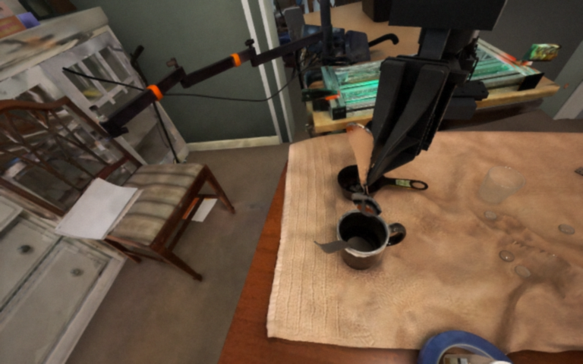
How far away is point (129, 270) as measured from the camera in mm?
1338

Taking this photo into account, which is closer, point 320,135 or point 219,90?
point 320,135

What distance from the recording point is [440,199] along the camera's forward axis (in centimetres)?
43.5

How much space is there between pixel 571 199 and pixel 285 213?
51.6 cm

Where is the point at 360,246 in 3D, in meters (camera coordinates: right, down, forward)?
(0.119, 0.110, 0.385)

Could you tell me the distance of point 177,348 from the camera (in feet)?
3.352

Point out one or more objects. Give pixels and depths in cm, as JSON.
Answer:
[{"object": "chair", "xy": [141, 214], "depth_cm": 97.4}, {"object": "paper sheet", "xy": [100, 202], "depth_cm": 104.3}, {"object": "dark brown mug", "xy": [353, 218], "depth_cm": 36.7}, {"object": "furniture", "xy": [23, 340], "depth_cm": 92.9}]

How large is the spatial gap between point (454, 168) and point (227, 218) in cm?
128.2

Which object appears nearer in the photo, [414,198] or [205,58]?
[414,198]

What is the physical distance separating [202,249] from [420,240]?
125.8cm

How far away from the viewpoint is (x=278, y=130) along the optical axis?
5.919 ft

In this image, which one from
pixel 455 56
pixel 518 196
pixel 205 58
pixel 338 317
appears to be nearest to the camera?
pixel 455 56

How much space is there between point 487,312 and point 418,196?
0.641ft

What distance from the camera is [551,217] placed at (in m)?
0.380

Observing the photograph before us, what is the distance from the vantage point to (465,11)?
194 mm

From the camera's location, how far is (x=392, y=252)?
0.386 meters

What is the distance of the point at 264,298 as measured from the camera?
1.230 ft

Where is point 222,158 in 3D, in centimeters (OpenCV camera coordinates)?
(-59.4, -20.4, 191.3)
